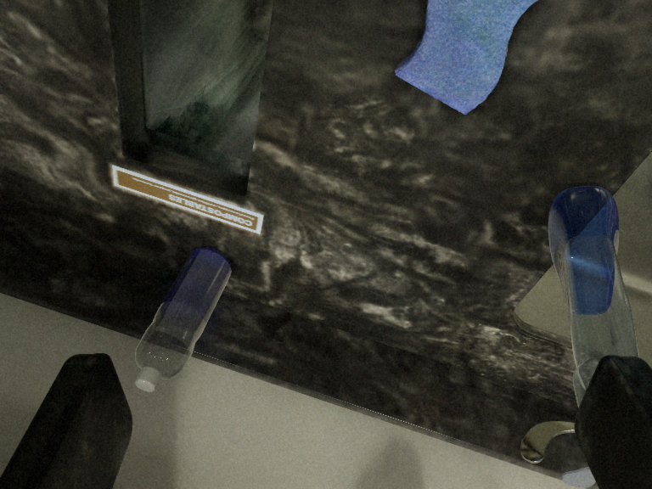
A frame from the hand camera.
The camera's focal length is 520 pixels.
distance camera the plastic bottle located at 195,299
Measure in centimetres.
59.6
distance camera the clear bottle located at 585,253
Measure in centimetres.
40.3
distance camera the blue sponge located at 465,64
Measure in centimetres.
39.0
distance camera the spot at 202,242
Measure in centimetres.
65.0
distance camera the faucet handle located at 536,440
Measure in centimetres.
63.5
